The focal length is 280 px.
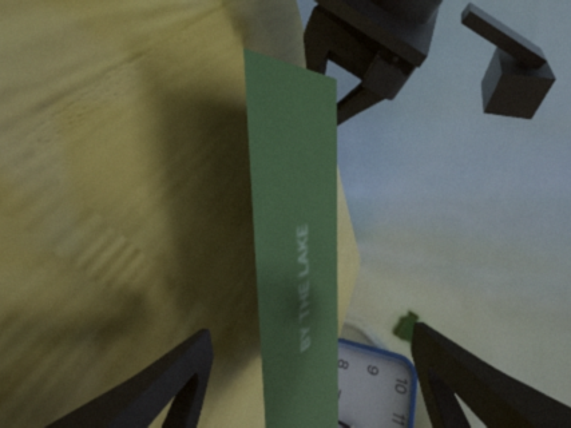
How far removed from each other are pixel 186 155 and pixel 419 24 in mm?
139

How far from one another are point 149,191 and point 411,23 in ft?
0.503

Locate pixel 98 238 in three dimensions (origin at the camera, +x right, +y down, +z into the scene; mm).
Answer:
(-71, 9, 112)

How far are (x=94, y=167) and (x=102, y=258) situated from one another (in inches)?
1.36

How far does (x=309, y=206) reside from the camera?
0.118 meters

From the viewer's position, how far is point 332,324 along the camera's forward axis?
13.9 centimetres

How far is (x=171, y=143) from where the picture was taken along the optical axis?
0.138 m

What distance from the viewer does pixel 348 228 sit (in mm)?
390

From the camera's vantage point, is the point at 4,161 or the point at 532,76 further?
the point at 532,76

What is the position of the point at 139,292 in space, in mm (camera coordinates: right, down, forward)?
(-63, 34, 128)

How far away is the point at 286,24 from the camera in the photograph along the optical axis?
0.221 metres

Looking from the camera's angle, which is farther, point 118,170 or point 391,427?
point 391,427

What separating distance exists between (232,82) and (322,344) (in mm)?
153

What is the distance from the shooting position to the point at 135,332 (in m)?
0.127

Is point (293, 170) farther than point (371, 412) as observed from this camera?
No

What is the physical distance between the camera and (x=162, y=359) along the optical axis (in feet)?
0.276

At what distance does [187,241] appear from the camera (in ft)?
0.489
